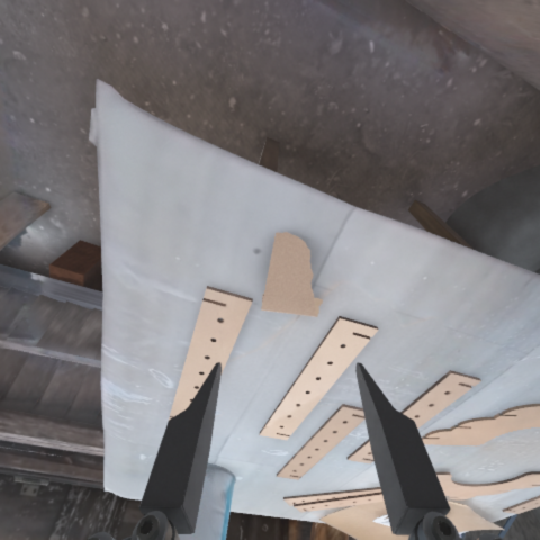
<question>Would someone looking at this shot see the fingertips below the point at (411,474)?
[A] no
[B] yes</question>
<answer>A</answer>
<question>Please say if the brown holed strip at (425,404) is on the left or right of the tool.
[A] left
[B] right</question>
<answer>B</answer>
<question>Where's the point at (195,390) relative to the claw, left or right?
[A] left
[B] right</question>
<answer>A</answer>
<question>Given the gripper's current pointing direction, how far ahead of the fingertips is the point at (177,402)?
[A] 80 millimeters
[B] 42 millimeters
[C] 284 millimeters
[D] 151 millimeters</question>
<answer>A</answer>
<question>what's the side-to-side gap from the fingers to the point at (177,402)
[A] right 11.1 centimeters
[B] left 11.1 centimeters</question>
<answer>B</answer>
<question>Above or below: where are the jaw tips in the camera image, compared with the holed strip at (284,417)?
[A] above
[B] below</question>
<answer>A</answer>
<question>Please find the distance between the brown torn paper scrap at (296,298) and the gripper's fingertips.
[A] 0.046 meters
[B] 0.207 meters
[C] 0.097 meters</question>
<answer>A</answer>
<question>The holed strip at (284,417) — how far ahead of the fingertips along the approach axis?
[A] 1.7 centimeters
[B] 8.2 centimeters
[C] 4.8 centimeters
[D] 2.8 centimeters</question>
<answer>B</answer>
